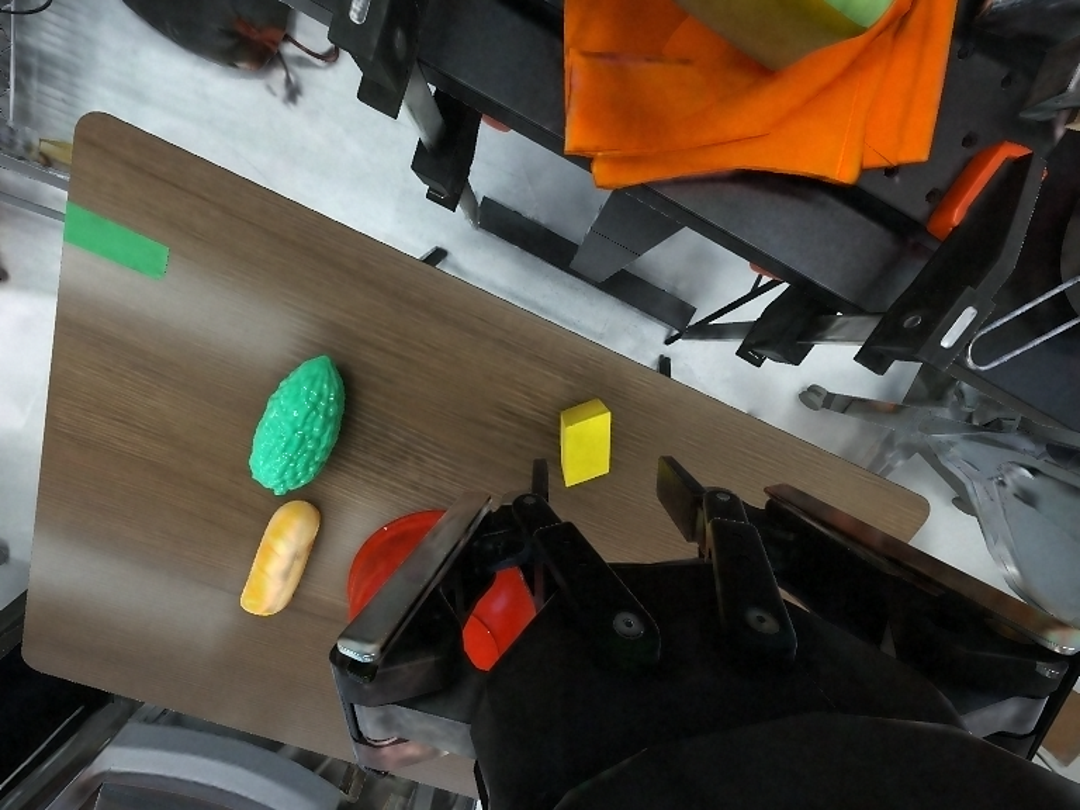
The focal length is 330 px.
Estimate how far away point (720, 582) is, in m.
0.074
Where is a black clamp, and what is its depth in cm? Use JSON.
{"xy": [926, 314], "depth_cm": 14.5}
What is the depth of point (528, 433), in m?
0.238
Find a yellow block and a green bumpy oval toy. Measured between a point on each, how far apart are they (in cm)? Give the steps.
Yellow block: at (595, 429), depth ≈ 19.7 cm
Green bumpy oval toy: at (283, 464), depth ≈ 19.6 cm
Gap across the image ≈ 18.7 cm
Depth gap = 19.7 - 19.6 = 0.1 cm
Total distance = √(gap across the image² + depth gap²) = √(18.7² + 0.1²) = 18.7 cm
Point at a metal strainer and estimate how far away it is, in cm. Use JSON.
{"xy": [1069, 262], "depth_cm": 16.8}
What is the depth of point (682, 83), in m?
0.141
